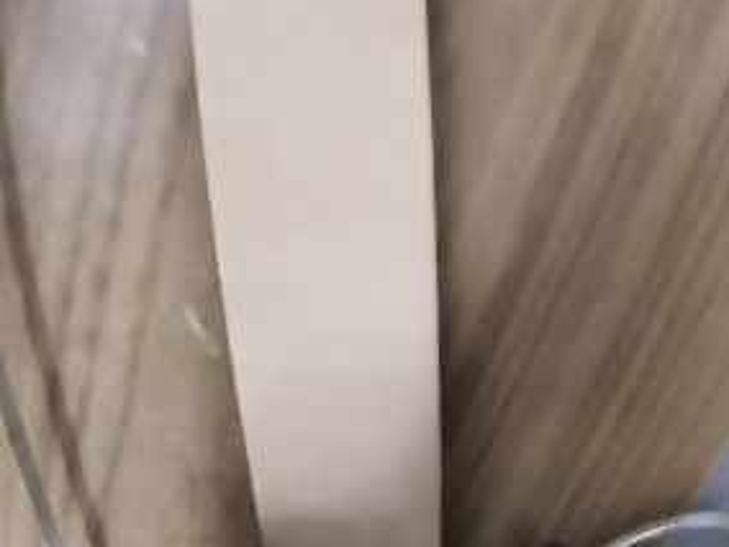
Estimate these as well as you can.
### For the surface at <240, 19> and the surface at <109, 363>, whose distance to the camera is larger?
the surface at <109, 363>

### Please tell me the depth of the surface at <558, 191> as seen from the camera.
10.5 centimeters

### how far away is the surface at <630, 204> from the camera in this shot
10.6 centimeters

### Determine whether the surface at <75, 522> is positioned at a distance of less than 6 centimeters from the camera. Reply YES or NO.
NO

### How far away from the viewer does the surface at <609, 260> sit?
10.9 centimeters

### how far between the surface at <75, 522> and the surface at <558, 191>
10.0 centimeters

### Give me the depth of the surface at <6, 44>.
9.3 centimeters

